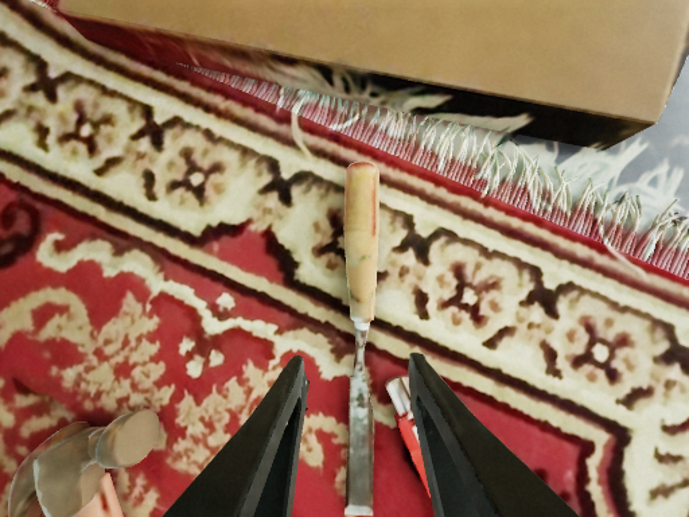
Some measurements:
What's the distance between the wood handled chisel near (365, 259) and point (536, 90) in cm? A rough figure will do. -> 17
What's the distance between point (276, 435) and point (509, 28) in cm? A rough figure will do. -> 28
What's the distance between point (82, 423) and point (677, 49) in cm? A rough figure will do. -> 51
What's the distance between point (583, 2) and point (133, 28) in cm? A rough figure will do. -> 34
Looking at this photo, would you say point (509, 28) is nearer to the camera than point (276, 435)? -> no
